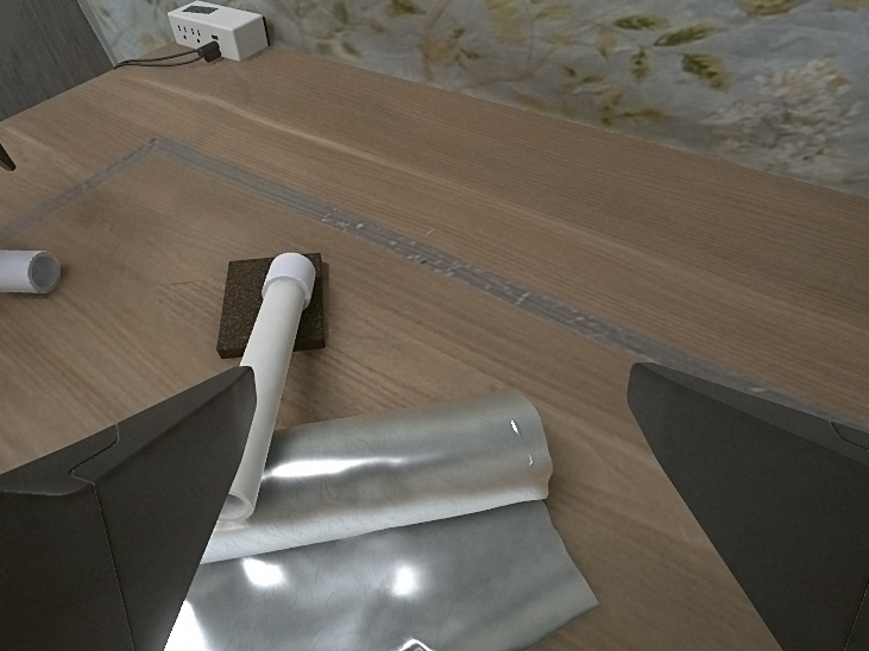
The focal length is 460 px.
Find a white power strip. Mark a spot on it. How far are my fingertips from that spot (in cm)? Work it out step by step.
Where the fingertips would meet: at (439, 387), depth ≈ 10.8 cm
White power strip: at (243, 35), depth ≈ 63.7 cm
Ahead = object depth - fingertip depth = 63.7 - 10.8 = 52.9 cm
Right of the fingertips ≈ -19.2 cm
Down from the fingertips ≈ -36.3 cm
Total distance = sqrt(ahead^2 + right^2 + down^2) = sqrt(52.9^2 + (-19.2)^2 + (-36.3)^2) = 67.0 cm
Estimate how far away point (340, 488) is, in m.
0.221
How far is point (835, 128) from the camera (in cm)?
38.7
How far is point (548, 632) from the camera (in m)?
0.218
